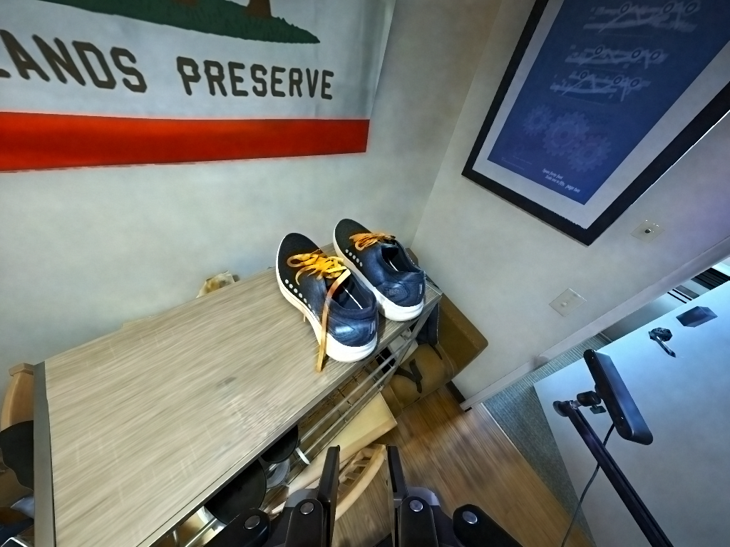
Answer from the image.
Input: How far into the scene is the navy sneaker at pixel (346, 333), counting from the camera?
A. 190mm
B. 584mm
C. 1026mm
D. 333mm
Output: D. 333mm
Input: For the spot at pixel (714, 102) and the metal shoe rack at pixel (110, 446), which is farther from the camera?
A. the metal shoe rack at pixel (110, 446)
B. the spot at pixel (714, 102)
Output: B. the spot at pixel (714, 102)
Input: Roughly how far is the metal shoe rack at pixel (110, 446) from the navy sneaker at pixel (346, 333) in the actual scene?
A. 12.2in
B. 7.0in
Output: A. 12.2in
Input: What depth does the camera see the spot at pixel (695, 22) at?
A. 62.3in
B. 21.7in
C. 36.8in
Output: B. 21.7in
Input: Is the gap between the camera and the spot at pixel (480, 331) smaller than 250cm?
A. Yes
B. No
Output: A. Yes
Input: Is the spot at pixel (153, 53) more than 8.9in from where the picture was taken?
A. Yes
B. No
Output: A. Yes
